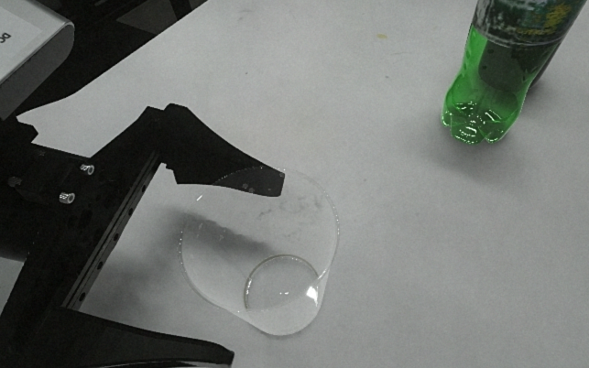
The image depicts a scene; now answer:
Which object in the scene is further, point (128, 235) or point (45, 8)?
point (128, 235)

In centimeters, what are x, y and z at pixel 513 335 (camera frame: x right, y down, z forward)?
(13.8, 9.5, 20.7)

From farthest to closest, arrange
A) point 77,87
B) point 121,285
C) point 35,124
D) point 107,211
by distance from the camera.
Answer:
point 77,87, point 35,124, point 121,285, point 107,211

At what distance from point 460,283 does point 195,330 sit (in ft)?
0.592

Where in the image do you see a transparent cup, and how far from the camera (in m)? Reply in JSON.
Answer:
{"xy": [272, 278], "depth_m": 0.242}

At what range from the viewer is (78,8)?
51.1 centimetres

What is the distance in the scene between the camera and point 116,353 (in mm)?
136

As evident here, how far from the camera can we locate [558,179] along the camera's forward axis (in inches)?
10.52

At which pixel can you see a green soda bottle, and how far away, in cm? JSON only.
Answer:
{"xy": [496, 42], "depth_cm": 22.1}

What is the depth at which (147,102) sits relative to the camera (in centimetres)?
37.0

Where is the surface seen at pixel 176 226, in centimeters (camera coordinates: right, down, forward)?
(-9.2, 3.3, 27.9)

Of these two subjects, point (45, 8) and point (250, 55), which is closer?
point (45, 8)

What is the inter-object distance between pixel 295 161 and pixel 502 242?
0.175m

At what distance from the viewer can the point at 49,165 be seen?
152 millimetres

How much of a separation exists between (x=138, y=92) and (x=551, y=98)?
0.424 meters

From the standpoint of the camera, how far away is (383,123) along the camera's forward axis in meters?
0.322

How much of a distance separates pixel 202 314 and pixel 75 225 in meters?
0.109

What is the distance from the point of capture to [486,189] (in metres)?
0.269

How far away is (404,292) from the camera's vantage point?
0.230 metres
